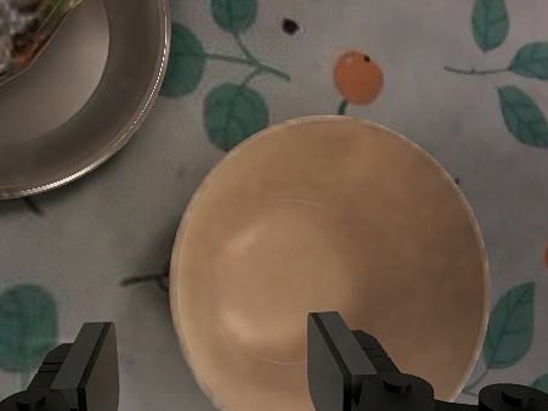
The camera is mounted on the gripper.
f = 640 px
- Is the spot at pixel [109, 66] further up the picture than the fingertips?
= yes
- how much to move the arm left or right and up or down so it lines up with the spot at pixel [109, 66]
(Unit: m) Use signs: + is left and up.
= (+0.040, +0.072)
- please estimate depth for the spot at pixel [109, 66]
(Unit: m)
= 0.268
